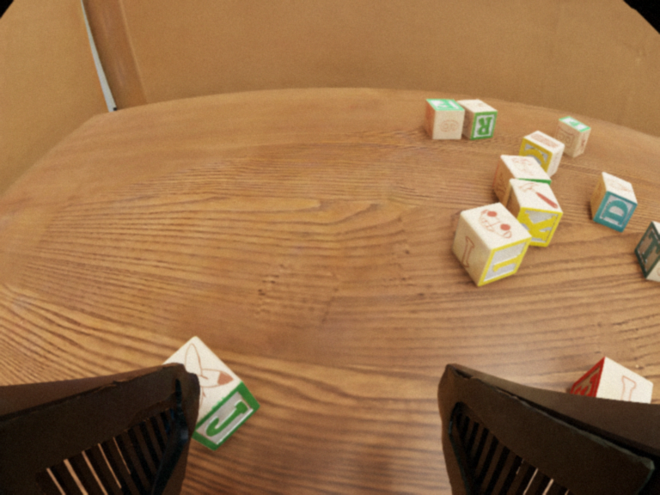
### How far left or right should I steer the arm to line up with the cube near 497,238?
Around 8.7 centimeters to the right.

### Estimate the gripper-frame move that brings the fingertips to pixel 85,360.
You'd move 13.5 centimeters to the left, 3.5 centimeters down and 5.4 centimeters forward.

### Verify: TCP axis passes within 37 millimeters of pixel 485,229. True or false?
false

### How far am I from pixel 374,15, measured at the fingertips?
43.0 centimeters.

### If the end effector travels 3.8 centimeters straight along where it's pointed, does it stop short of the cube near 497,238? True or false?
true

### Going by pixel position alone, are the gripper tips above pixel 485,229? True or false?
False.

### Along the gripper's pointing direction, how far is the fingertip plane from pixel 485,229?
Roughly 7.9 centimeters.

